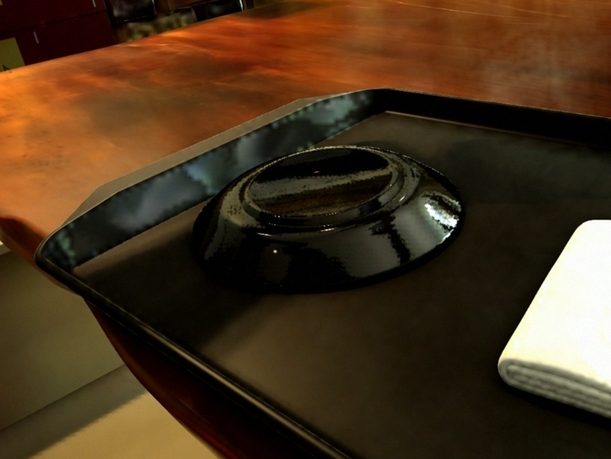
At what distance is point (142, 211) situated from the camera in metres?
0.36

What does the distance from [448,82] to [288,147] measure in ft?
0.65

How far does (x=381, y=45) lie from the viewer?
0.70 metres

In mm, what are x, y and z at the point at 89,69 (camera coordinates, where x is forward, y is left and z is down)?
(795, 278, -207)

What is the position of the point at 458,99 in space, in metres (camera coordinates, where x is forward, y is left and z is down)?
(0.443, -0.113, -0.097)

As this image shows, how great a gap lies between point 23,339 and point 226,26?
2.348 ft

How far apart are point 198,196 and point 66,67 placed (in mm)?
539

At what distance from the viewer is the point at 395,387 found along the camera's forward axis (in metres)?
0.22

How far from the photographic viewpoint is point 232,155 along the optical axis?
1.341 ft

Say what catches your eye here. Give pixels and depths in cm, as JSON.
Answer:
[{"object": "black saucer", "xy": [292, 221], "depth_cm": 30.4}]

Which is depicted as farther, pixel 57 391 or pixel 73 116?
pixel 57 391

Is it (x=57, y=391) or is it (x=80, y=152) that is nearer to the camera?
(x=80, y=152)

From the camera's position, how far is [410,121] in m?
0.46

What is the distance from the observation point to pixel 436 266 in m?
0.29

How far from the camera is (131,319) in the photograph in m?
0.26

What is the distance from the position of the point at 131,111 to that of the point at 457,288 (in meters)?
0.43

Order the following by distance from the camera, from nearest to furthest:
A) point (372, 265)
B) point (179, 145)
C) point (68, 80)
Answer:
point (372, 265), point (179, 145), point (68, 80)

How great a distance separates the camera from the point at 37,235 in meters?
0.39
